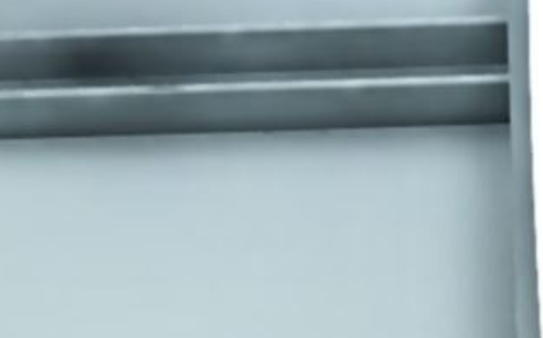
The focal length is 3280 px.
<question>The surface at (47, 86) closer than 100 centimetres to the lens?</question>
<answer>Yep</answer>
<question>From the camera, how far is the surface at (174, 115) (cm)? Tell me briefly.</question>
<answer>It's about 69.9 centimetres away.</answer>
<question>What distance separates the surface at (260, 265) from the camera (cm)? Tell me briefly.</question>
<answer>The surface at (260, 265) sits about 66.7 centimetres away.</answer>
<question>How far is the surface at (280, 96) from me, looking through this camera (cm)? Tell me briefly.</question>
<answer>About 69.5 centimetres from the camera.</answer>
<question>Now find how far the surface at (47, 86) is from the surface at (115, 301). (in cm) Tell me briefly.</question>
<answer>It's about 7.5 centimetres.</answer>
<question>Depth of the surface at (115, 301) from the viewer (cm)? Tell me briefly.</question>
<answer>Roughly 66.1 centimetres from the viewpoint.</answer>
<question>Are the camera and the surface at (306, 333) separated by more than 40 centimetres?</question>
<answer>Yep</answer>
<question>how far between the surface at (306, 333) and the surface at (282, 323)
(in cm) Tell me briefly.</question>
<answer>I get 0.6 centimetres.</answer>
